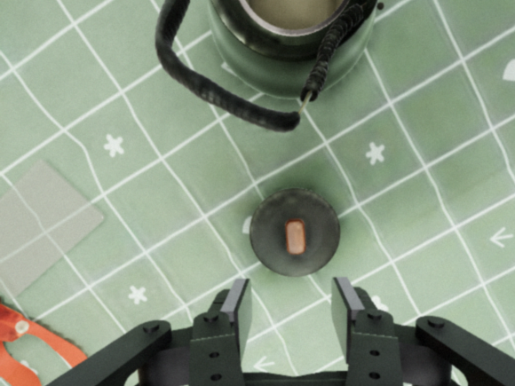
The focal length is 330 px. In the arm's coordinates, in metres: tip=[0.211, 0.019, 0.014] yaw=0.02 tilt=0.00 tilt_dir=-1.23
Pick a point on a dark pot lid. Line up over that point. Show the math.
Dark pot lid: at (277, 241)
Where the gripper would land: (290, 260)
Error right in the picture ≈ -0.008 m
Error up in the picture ≈ 0.013 m
Picture right, in the arm's axes = (cos(yaw), sin(yaw)) = (cos(0.02), sin(0.02)) = (1.000, 0.020)
Picture up, in the arm's axes = (-sin(yaw), cos(yaw)) = (-0.020, 1.000)
Move = error right × picture right + error up × picture up = -0.008 × (1.000, 0.020) + 0.013 × (-0.020, 1.000) = (-0.008, 0.013) m
Goal = tip + move = (0.211, 0.019) + (-0.008, 0.013) = (0.203, 0.032) m
Length of the move = √((-0.008)² + 0.013²) = 0.015 m
Lined up before moving (within 0.02 m)? 0.015 < 0.02, so yes
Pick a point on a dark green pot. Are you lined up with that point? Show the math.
Dark green pot: at (302, 69)
Where the gripper would land: (290, 260)
Error right in the picture ≈ 0.008 m
Error up in the picture ≈ 0.107 m
Picture right, in the arm's axes = (cos(yaw), sin(yaw)) = (cos(0.02), sin(0.02)) = (1.000, 0.020)
Picture up, in the arm's axes = (-sin(yaw), cos(yaw)) = (-0.020, 1.000)
Move = error right × picture right + error up × picture up = 0.008 × (1.000, 0.020) + 0.107 × (-0.020, 1.000) = (0.006, 0.107) m
Goal = tip + move = (0.211, 0.019) + (0.006, 0.107) = (0.217, 0.126) m
Length of the move = √(0.006² + 0.107²) = 0.107 m
Lined up (within 0.02 m)? 0.107 ≥ 0.02, so no
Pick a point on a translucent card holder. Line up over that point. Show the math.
Translucent card holder: at (39, 209)
Where the gripper would land: (290, 260)
Error right in the picture ≈ -0.167 m
Error up in the picture ≈ 0.035 m
Picture right, in the arm's axes = (cos(yaw), sin(yaw)) = (cos(0.02), sin(0.02)) = (1.000, 0.020)
Picture up, in the arm's axes = (-sin(yaw), cos(yaw)) = (-0.020, 1.000)
Move = error right × picture right + error up × picture up = -0.167 × (1.000, 0.020) + 0.035 × (-0.020, 1.000) = (-0.168, 0.032) m
Goal = tip + move = (0.211, 0.019) + (-0.168, 0.032) = (0.043, 0.051) m
Length of the move = √((-0.168)² + 0.032²) = 0.171 m
Lined up before moving (within 0.02 m)? 0.171 ≥ 0.02, so no
